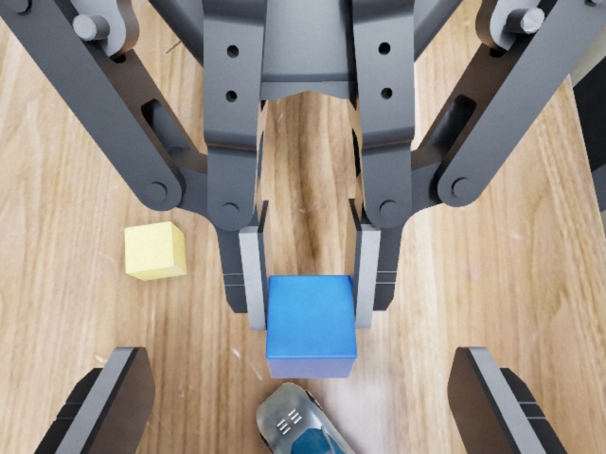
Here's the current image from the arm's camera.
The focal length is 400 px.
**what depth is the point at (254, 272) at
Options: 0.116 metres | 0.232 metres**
0.116 metres

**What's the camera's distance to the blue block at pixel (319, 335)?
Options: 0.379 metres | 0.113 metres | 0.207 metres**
0.113 metres

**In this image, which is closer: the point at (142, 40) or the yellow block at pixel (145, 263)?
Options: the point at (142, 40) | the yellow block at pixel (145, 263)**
the yellow block at pixel (145, 263)

